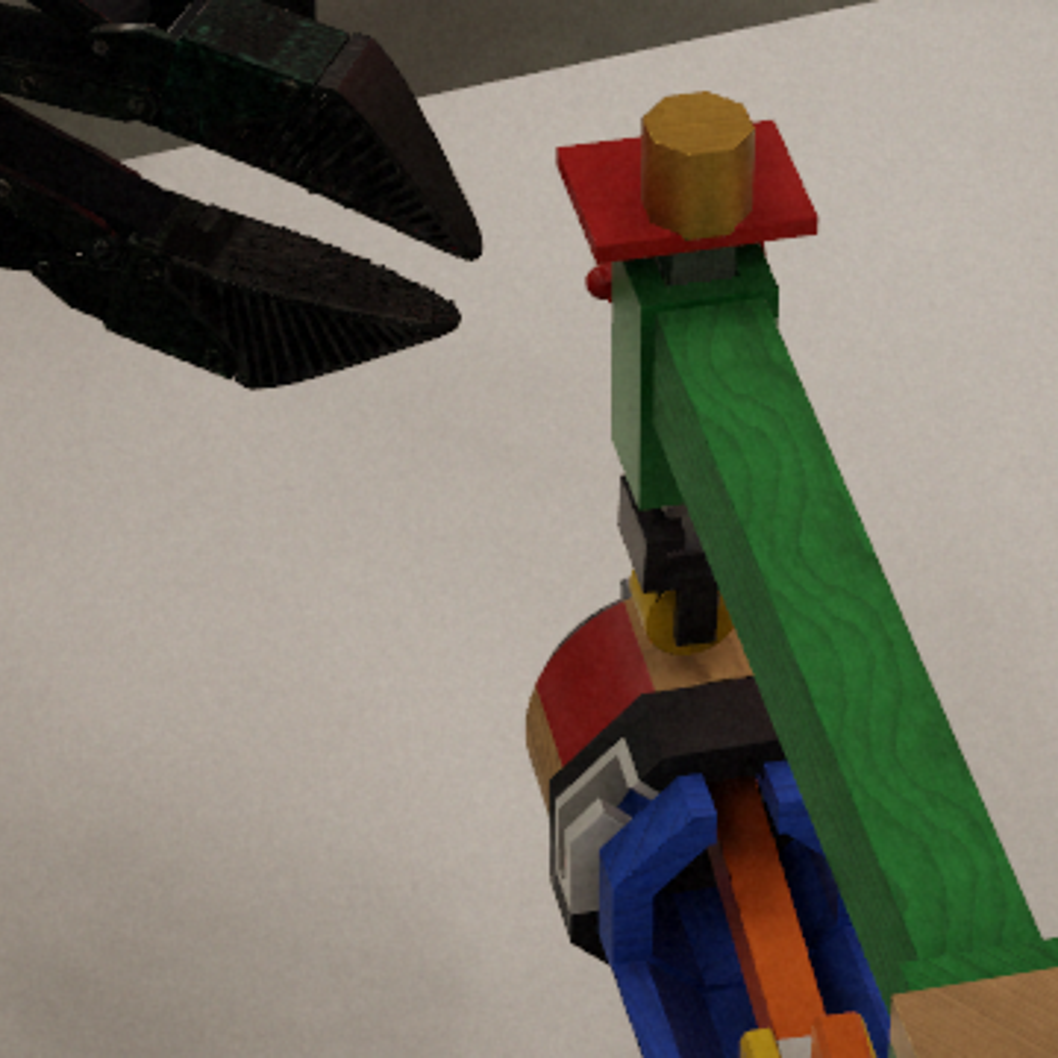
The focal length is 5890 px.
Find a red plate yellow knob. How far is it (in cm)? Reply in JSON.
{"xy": [697, 180], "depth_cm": 121.9}
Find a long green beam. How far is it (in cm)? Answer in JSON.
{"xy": [733, 409], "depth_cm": 120.8}
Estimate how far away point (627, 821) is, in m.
1.29
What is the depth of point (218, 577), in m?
1.55
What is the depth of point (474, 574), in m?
1.55
